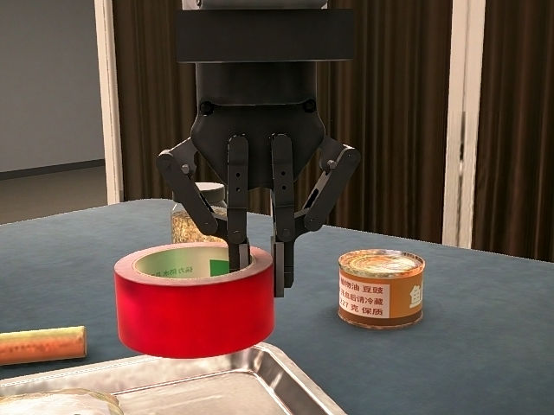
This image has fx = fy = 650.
distance from camera to the long rod at pixel column 29, row 341 - 54.0 cm
real distance the long rod at pixel column 29, row 341 to the red tape roll at pixel column 172, row 323 - 21.9 cm
Distance (the point at column 536, row 7, the point at column 366, row 27) - 34.5 cm
the red tape roll at pixel column 172, row 323 camera distance - 38.1 cm
the point at column 482, row 113 depth - 126.9 cm
the point at column 76, row 354 to the point at column 395, row 158 dist - 97.1 cm
the point at column 528, row 103 to the point at column 482, row 113 dist - 8.6 cm
